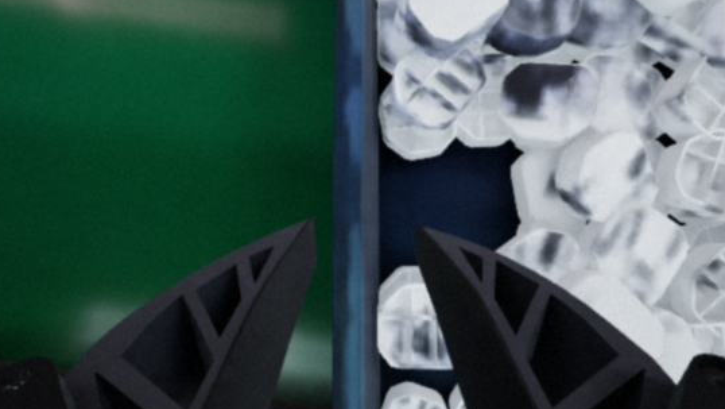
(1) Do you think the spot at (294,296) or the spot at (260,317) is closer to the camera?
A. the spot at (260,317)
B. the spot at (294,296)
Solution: A.
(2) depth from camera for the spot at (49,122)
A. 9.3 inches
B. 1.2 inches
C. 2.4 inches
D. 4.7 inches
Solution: A.
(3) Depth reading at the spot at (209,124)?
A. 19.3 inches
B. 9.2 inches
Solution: B.
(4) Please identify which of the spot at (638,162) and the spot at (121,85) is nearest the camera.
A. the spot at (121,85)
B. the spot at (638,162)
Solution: B.
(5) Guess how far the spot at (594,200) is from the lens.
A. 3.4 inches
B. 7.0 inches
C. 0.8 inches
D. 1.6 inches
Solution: B.
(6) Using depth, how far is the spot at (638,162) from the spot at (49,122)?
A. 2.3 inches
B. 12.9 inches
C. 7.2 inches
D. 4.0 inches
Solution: B.
